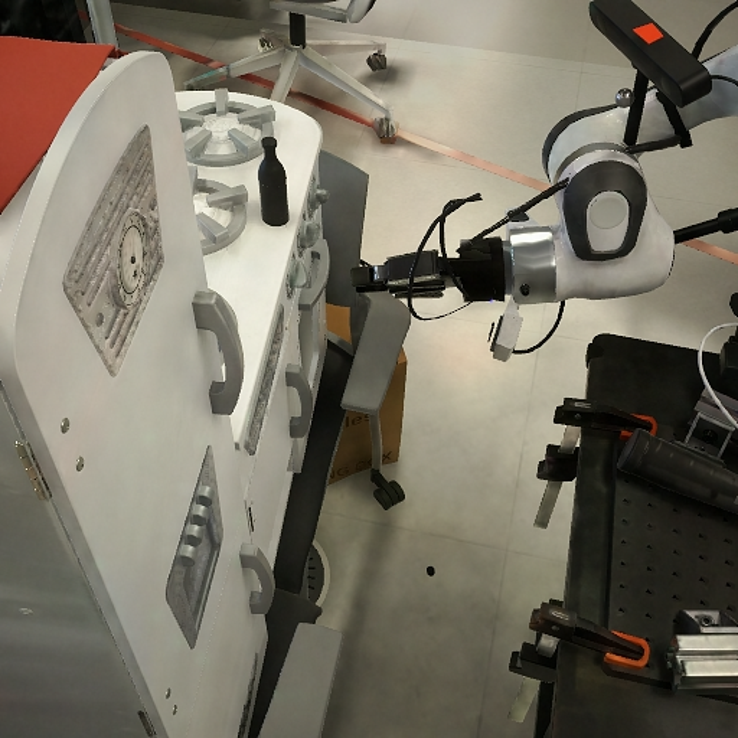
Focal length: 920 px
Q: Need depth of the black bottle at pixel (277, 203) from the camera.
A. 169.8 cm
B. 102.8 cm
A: B
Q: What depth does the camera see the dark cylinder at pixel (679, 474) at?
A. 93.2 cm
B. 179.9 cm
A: A
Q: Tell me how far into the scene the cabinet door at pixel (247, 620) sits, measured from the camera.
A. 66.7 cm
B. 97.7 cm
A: B
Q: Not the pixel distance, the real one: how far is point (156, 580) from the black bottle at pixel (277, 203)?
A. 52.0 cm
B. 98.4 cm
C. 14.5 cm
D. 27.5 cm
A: A
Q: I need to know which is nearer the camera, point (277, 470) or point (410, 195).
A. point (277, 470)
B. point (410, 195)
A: A
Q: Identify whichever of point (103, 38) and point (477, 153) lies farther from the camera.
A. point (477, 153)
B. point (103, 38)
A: A
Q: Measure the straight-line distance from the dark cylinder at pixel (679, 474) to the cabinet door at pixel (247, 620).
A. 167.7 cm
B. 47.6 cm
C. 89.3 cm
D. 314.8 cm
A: B
